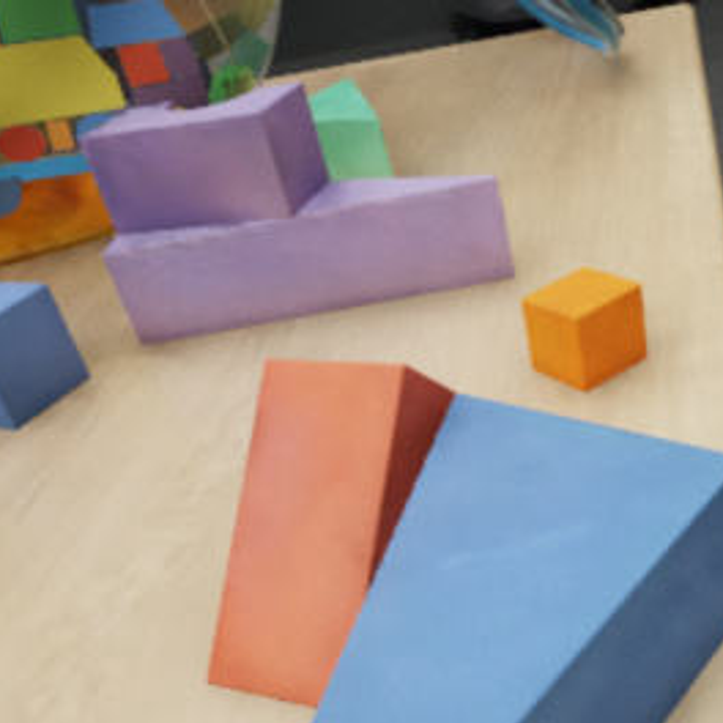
(1) In actual size, not how it looks in the picture, is the small purple arch block @ x=245, y=151 or the long purple wedge block @ x=340, y=242 bigger?
Solution: the long purple wedge block
(2) will need to grip the long purple wedge block @ x=340, y=242, how wide is it
Solution: about 39 millimetres
(3) Which object lies further away from the lens, the tiny orange cube or the long blue wedge block @ x=633, y=554?
Solution: the tiny orange cube
(4) I'm wondering whether the tiny orange cube is less wide than 50 millimetres. (yes/no)
Solution: yes
